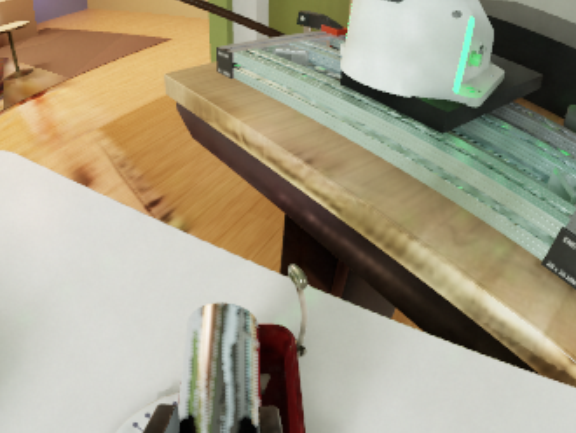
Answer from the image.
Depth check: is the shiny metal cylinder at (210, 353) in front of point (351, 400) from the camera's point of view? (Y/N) Y
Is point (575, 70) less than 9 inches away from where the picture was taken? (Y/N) N
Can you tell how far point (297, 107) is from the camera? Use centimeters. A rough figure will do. Estimated at 45 centimeters.
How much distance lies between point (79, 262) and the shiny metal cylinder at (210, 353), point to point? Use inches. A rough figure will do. It's about 7 inches.
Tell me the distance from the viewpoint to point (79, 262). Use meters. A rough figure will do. Estimated at 0.27 meters.
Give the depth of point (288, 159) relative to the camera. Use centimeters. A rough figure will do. Around 38 centimeters.
